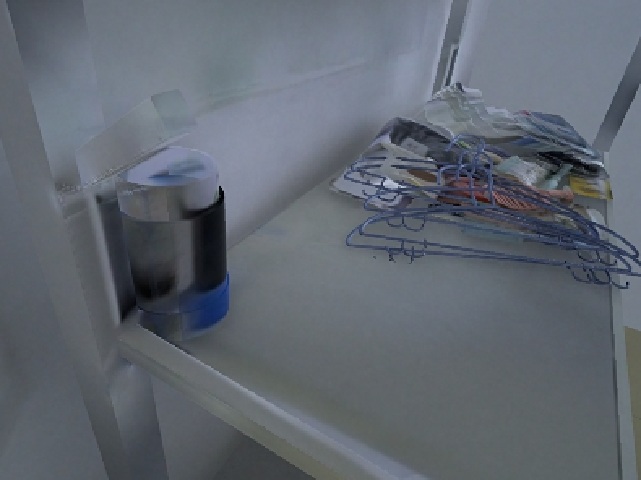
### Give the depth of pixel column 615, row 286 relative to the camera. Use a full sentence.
The camera depth at pixel column 615, row 286 is 59.9 cm.

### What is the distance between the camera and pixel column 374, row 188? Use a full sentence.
In this image, the depth of pixel column 374, row 188 is roughly 77.0 cm.

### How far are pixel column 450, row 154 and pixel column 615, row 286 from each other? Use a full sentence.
Pixel column 450, row 154 and pixel column 615, row 286 are 38.5 cm apart.

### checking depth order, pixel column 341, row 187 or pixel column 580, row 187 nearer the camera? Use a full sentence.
Looking at pixel column 341, row 187 and pixel column 580, row 187, the camera sits closer to pixel column 341, row 187.

